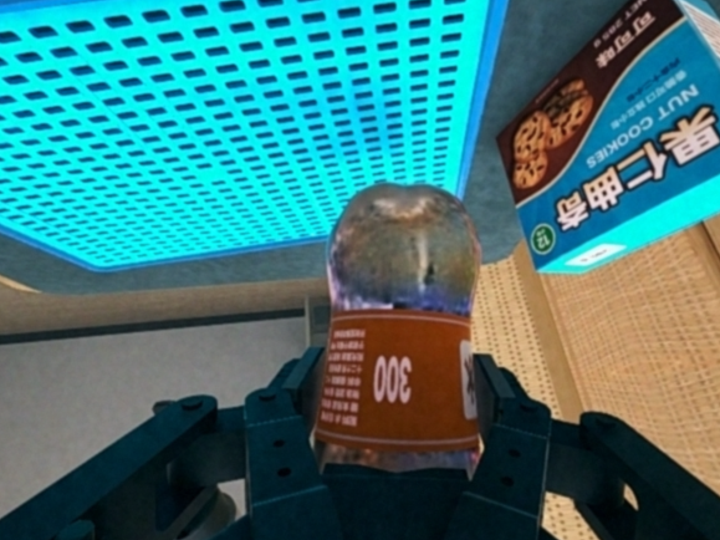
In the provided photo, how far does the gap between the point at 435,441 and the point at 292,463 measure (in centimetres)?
4.9

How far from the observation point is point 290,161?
0.19 meters

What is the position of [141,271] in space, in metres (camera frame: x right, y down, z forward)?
(-0.308, -0.003, 0.581)

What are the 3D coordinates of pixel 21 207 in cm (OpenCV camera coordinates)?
(-18.1, -3.6, 22.3)

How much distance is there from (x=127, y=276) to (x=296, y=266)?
0.24 metres

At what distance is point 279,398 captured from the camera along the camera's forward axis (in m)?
0.11

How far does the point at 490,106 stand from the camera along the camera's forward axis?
30.4 cm

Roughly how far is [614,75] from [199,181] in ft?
0.88

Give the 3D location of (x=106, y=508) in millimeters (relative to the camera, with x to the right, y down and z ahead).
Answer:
(-46, 43, 80)

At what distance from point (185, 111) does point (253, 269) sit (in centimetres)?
46.6

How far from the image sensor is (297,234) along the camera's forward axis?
0.27 meters

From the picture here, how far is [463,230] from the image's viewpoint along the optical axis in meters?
0.13

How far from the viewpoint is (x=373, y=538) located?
6.8 centimetres

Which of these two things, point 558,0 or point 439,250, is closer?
point 439,250

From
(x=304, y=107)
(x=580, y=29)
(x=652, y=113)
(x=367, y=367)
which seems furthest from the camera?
(x=580, y=29)

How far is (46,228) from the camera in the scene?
245 millimetres

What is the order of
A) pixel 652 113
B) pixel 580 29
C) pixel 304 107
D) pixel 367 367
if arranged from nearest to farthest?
pixel 367 367
pixel 304 107
pixel 652 113
pixel 580 29

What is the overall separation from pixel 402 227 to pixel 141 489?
0.09 metres

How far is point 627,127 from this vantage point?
21.9 cm

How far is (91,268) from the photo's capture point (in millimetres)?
294

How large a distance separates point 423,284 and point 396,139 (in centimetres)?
9.5

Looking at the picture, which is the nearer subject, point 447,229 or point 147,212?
point 447,229

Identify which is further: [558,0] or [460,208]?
[558,0]
